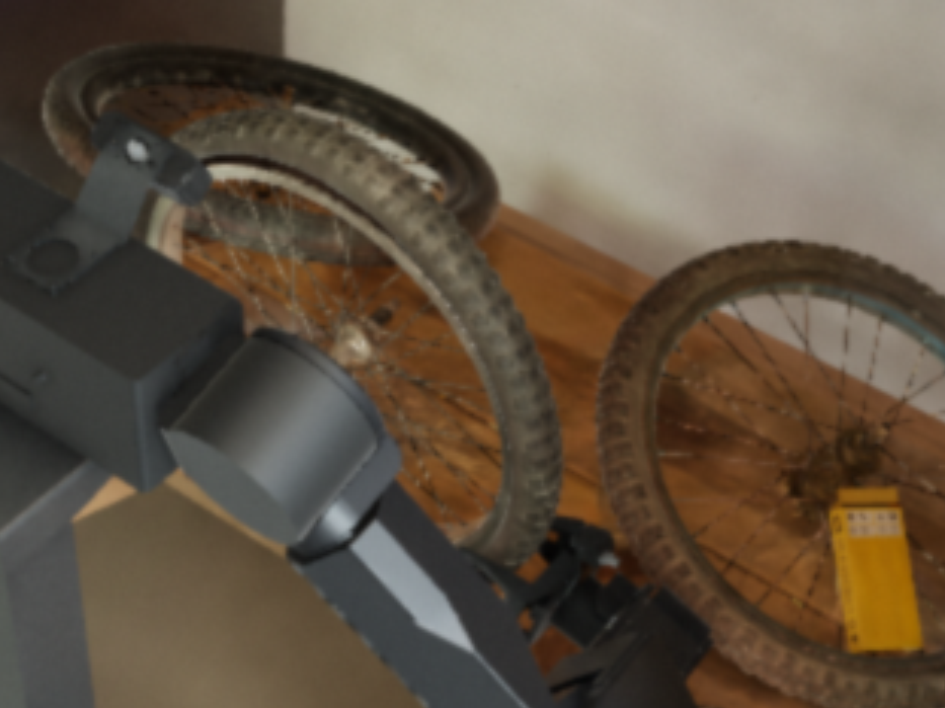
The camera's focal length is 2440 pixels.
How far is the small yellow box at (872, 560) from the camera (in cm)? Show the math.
Actual span ≈ 15.3 cm
Edge pixels: (862, 489), (887, 652)
Apparent span = √((887 − 862)² + (652 − 489)²) = 165 px
Depth = focal length × actual span / apparent span = 2440 × 15.3 / 165 = 226.3 cm
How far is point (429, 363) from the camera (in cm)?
253.0
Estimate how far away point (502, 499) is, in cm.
210.7
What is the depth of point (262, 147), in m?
2.042
